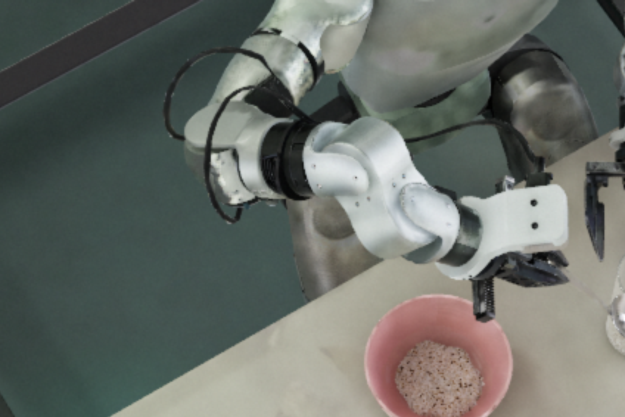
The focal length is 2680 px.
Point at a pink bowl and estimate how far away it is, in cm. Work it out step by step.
Pixel: (485, 341)
Endpoints: (364, 364), (512, 364)
Span in the image = 512 - 364 = 148 px
Physical span: about 13.4 cm
Distance from the camera = focal length * physical span / span in the image = 2680 * 13.4 / 148 = 242.6 cm
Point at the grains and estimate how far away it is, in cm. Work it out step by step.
Pixel: (428, 388)
Endpoints: (415, 345), (461, 415)
Span in the image = sqrt((461 - 415)^2 + (415 - 345)^2) = 84 px
Physical span: about 8.1 cm
Distance from the camera = focal length * physical span / span in the image = 2680 * 8.1 / 84 = 258.4 cm
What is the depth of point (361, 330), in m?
2.490
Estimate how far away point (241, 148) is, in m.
2.102
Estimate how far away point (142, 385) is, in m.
3.294
